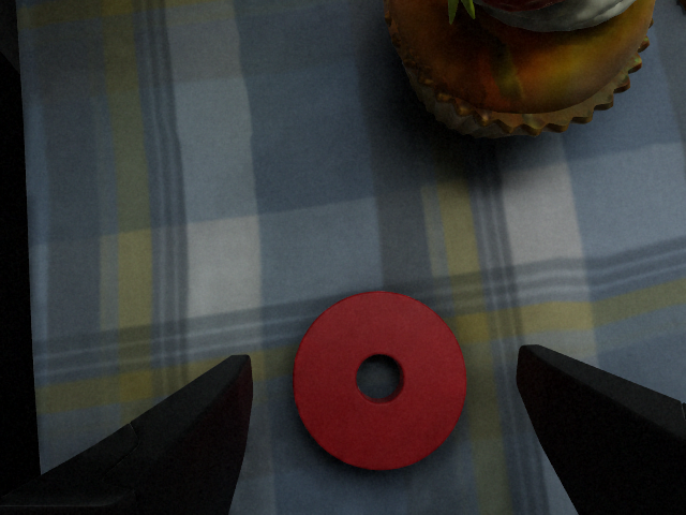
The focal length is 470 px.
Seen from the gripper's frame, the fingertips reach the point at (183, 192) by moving 53 mm left, 36 mm up and 37 mm forward.
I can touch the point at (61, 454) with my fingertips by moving 82 mm left, 27 mm down and 8 mm forward.
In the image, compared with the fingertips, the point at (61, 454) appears lower.
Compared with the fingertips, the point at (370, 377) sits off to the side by 2 mm left.
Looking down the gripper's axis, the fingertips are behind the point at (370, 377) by 15 mm.
